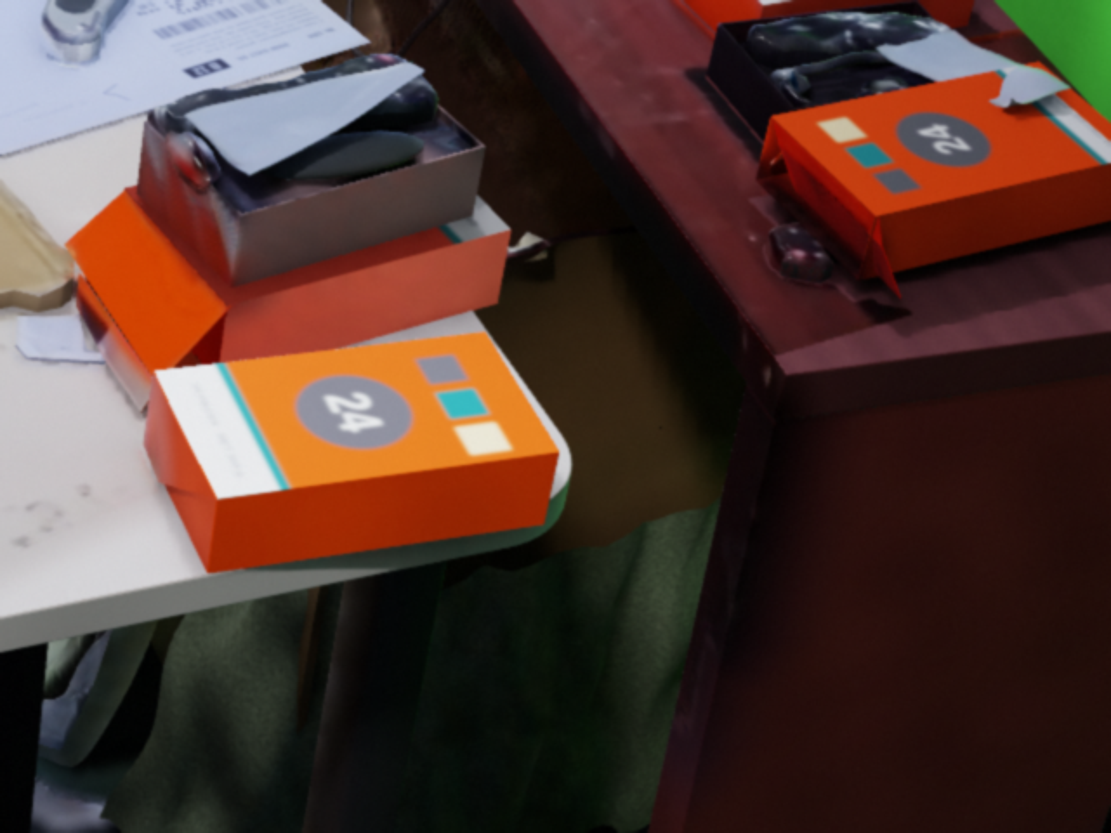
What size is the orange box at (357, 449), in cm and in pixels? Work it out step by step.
True size: about 17.9 cm
Opposite edges: (154, 475), (543, 426)
Apparent size = sqrt((543 - 154)^2 + (475 - 426)^2) = 392 px
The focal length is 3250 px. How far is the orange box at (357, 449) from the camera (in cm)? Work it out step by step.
Depth = focal length * true size / apparent size = 3250 * 17.9 / 392 = 148.4 cm
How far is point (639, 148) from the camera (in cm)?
184.9
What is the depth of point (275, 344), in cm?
156.0
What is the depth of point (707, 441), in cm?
231.6
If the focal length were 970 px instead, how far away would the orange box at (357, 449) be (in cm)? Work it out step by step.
Depth = focal length * true size / apparent size = 970 * 17.9 / 392 = 44.3 cm
